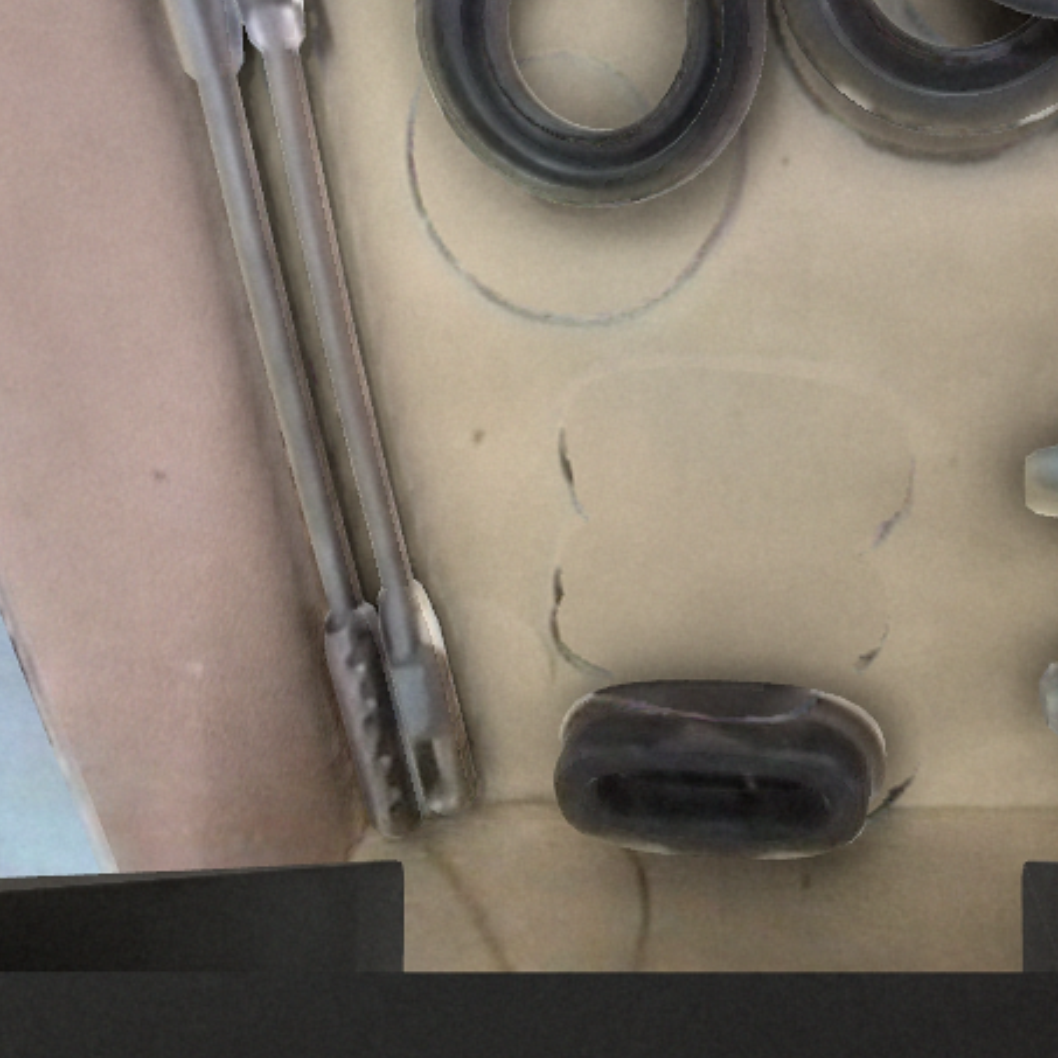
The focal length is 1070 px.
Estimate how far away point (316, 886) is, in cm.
8.4
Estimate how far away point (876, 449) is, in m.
0.151
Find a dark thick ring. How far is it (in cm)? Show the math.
Location: (799, 741)
Endpoints: (558, 759), (884, 778)
Size in pixels = √((884 - 558)² + (778 - 759)²) = 327 px
Actual size ≈ 4.8 cm
Distance from the camera = focal length · actual size / size in pixels = 1070 · 4.8 / 327 = 15.7 cm
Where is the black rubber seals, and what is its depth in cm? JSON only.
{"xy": [848, 29], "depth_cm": 13.1}
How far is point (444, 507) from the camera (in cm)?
16.6
